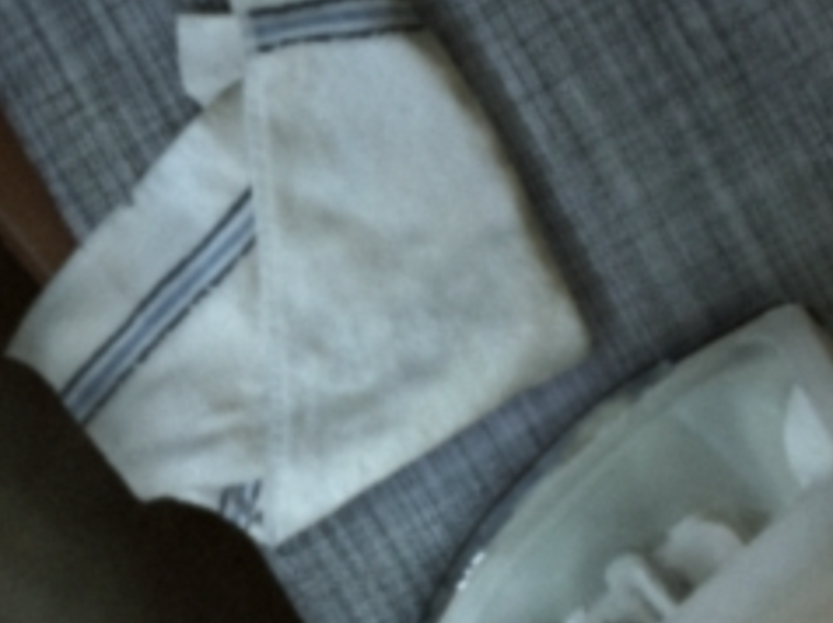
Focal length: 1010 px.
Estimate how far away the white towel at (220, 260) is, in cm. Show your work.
True size ≈ 21.1 cm
Edge pixels: (38, 370), (479, 105)
Apparent size = √((479 - 38)² + (370 - 105)²) = 514 px
Distance = focal length × true size / apparent size = 1010 × 21.1 / 514 = 41.5 cm
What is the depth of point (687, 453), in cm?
36.4
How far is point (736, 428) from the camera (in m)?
0.35
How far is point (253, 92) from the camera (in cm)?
39.7
